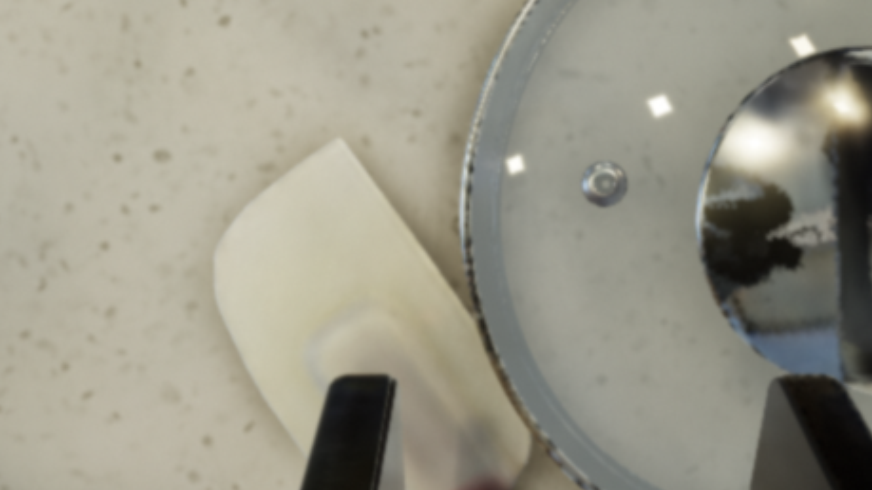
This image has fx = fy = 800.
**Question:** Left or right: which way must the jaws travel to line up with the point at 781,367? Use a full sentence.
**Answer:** Horizontally, the point at 781,367 is offset from the gripper to the right.

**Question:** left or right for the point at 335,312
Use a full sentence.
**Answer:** To line up with the point at 335,312, the gripper must shift left.

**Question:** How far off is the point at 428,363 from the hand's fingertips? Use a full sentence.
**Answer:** Right now, the point at 428,363 is 98 millimetres from the gripper tips.

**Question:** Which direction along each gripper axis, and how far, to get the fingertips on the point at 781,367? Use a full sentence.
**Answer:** In the end effector's own frame, reaching the point at 781,367 takes a move of 54 millimetres right, 44 millimetres down and 68 millimetres forward.

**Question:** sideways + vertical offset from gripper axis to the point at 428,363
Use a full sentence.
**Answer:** The alignment correction needed for the point at 428,363 in gripper coordinates is 24 millimetres left and 52 millimetres down.

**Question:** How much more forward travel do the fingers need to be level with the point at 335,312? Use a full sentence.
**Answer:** The gripper's remaining advance to be level with the point at 335,312 is 85 millimetres.

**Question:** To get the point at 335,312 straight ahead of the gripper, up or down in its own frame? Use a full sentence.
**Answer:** In the gripper's frame, the vertical direction toward the point at 335,312 is down.

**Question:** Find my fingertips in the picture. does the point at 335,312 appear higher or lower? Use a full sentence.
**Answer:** The point at 335,312 is higher in the picture.

